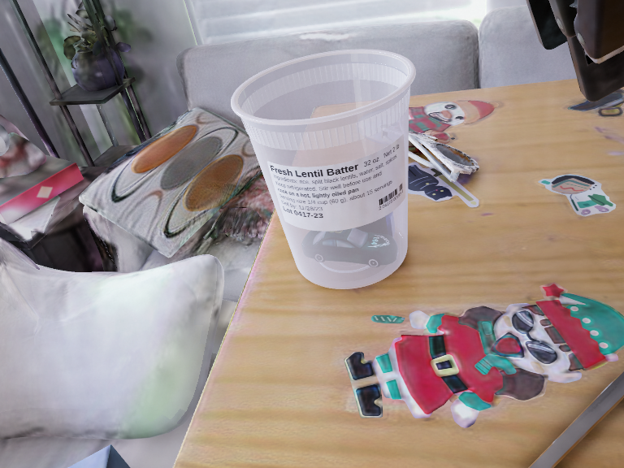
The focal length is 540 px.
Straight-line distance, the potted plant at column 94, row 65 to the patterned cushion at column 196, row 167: 690 mm.
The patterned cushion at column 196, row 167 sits 1423 mm from the camera.
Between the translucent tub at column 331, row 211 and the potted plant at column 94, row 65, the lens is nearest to the translucent tub.
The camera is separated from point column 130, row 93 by 1964 mm.
